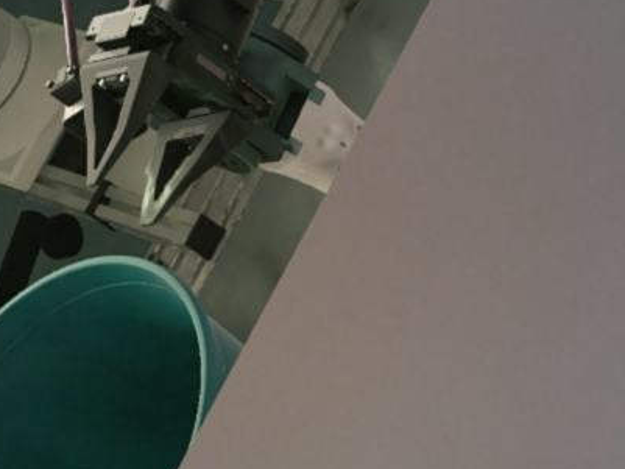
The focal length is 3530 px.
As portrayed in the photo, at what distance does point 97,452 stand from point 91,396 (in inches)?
1.60

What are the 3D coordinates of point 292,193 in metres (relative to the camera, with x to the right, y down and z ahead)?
(-0.017, -0.034, 2.927)

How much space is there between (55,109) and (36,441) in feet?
3.317

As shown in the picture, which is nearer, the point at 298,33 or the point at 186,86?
the point at 186,86

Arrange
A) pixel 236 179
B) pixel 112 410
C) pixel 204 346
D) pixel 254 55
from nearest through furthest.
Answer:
pixel 204 346 → pixel 112 410 → pixel 254 55 → pixel 236 179

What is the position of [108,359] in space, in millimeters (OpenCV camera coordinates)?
(-122, 75, 2109)

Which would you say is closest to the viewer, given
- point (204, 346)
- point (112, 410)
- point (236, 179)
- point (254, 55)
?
point (204, 346)

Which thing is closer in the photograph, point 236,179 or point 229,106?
point 229,106

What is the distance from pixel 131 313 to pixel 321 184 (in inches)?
14.75

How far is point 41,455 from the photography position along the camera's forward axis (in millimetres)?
2126

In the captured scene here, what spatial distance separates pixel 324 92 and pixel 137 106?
1.344ft

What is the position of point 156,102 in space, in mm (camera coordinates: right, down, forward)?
(-89, -75, 2008)

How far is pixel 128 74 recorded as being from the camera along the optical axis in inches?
79.16

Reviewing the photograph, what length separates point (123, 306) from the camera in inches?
81.47

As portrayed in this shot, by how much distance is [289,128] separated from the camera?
7.852 feet

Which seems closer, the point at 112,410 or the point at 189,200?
the point at 112,410

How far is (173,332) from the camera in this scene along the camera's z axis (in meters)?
2.083

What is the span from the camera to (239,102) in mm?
2036

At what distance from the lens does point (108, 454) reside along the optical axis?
7.052 ft

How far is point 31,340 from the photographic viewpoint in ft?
6.856

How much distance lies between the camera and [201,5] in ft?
6.694

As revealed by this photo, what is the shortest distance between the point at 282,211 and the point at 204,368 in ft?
3.279

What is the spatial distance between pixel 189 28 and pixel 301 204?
0.898 m
